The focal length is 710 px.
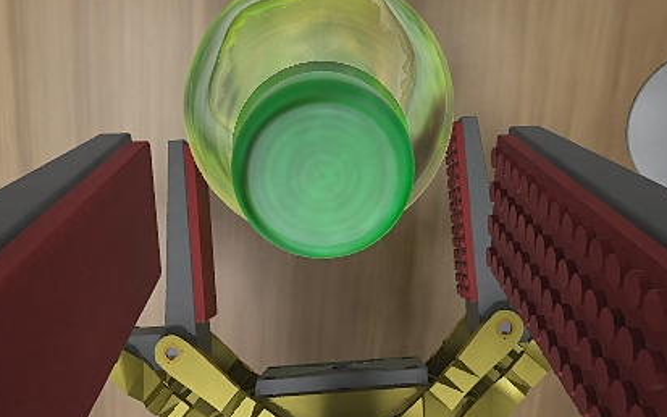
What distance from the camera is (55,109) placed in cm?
30.6

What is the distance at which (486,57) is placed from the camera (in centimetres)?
30.5

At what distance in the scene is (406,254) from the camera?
0.33 meters

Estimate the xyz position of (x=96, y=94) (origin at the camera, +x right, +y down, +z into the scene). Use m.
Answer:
(-0.102, -0.049, 0.304)

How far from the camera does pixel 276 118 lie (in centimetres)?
10.9

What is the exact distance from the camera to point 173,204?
0.722 feet

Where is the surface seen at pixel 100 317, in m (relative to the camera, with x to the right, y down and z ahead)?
(-0.026, 0.012, 0.079)

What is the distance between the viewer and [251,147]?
11.1 centimetres

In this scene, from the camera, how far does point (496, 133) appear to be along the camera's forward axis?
1.035 ft

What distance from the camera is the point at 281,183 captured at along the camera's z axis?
11.2cm

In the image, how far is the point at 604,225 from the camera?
6.7cm

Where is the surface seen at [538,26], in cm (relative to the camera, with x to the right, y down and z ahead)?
(8.6, -7.7, 30.2)
